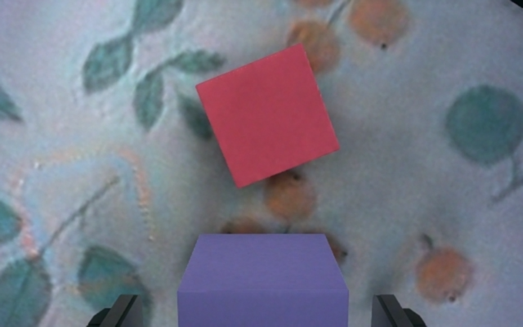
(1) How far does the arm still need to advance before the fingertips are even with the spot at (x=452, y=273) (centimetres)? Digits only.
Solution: 1.2
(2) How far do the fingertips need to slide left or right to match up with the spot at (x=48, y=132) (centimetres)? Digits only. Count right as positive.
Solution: -8.1
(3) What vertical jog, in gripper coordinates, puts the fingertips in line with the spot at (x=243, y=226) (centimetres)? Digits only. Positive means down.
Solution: -2.9
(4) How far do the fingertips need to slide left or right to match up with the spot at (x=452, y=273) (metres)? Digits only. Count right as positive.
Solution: +0.079
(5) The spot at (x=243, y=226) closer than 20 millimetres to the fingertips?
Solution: no
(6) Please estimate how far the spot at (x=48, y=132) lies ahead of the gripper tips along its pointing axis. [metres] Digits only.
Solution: 0.013
